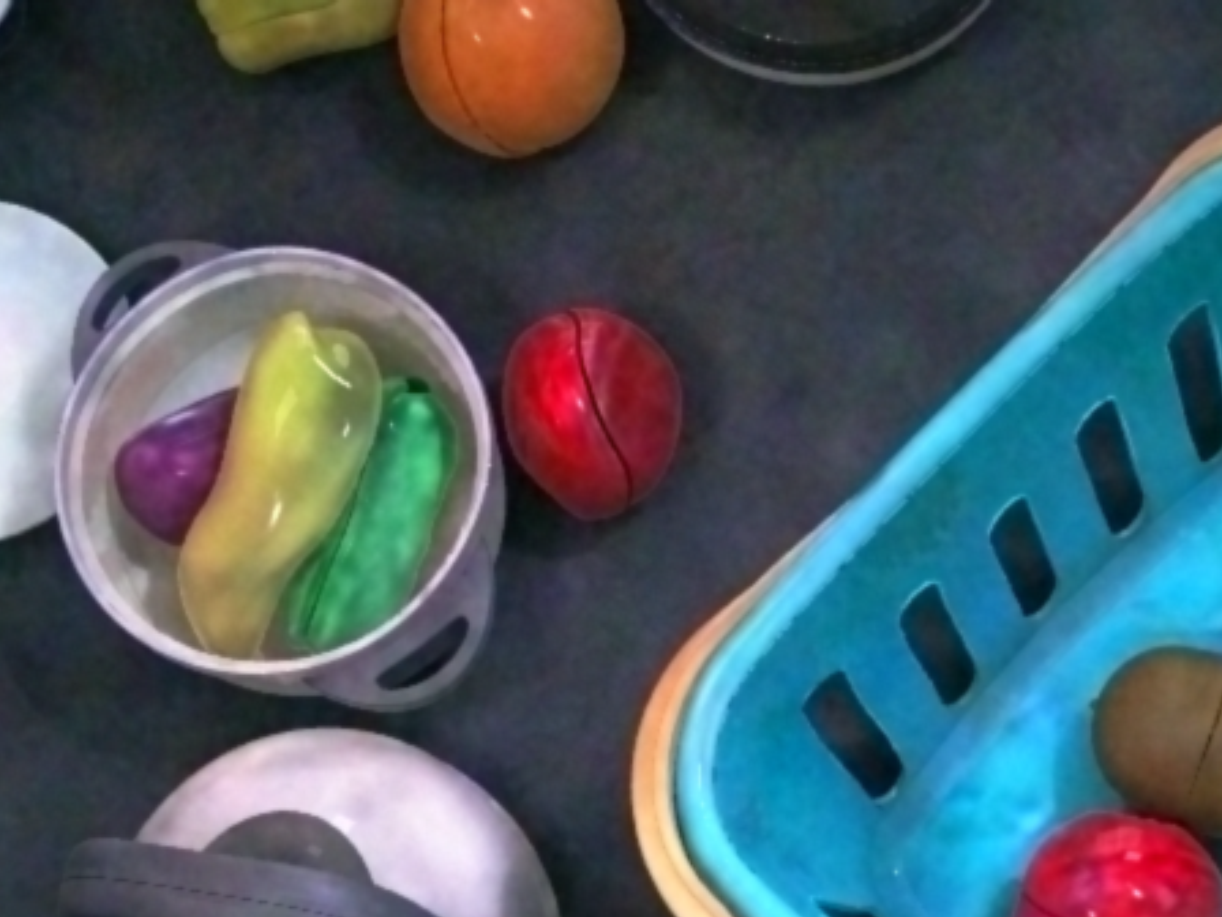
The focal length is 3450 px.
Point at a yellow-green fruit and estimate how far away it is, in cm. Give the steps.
Location: (328, 413)
Endpoints: (220, 470), (340, 512)
Apparent size = √((340 − 220)² + (512 − 470)²) = 127 px
Actual size ≈ 3.4 cm
Distance = focal length × actual size ÷ apparent size = 3450 × 3.4 ÷ 127 = 92.4 cm
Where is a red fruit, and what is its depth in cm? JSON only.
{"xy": [1149, 882], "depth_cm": 86.9}
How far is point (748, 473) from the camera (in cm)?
95.5
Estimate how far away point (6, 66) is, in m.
1.003
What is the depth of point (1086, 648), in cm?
93.3
